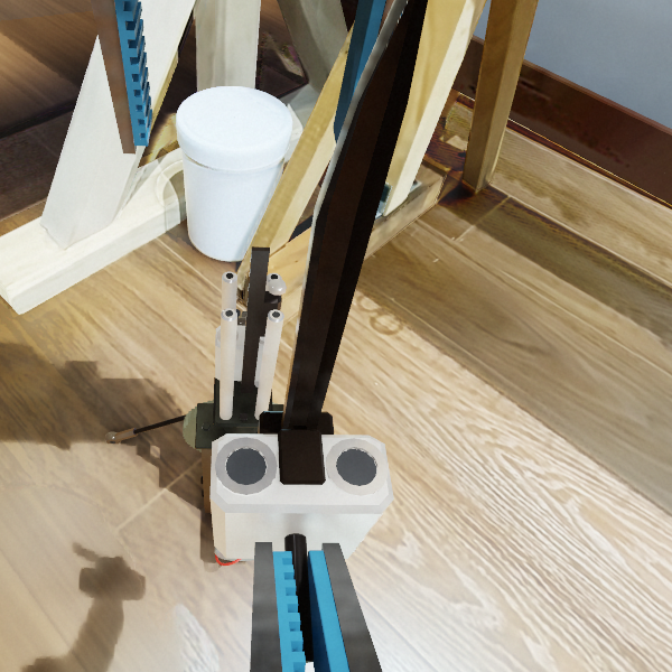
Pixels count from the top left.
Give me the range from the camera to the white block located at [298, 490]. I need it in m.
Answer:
About 0.098 meters
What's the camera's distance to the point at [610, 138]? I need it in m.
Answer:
About 0.850 meters
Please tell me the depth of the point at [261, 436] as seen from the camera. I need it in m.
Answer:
About 0.103 meters
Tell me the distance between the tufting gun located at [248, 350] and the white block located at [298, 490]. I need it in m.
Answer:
About 0.189 meters
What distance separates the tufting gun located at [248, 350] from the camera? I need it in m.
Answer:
About 0.280 meters
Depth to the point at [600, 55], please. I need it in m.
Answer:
About 0.822 meters
